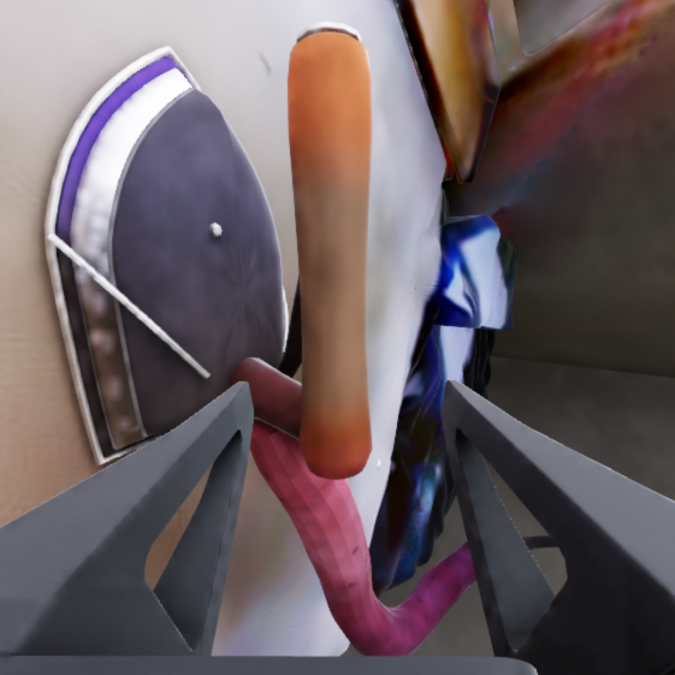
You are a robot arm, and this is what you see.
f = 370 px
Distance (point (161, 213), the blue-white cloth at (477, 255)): 24.7 inches
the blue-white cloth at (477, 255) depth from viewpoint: 27.2 inches
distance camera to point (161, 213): 7.0 inches
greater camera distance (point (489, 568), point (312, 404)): point (312, 404)
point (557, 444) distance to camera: 2.8 inches
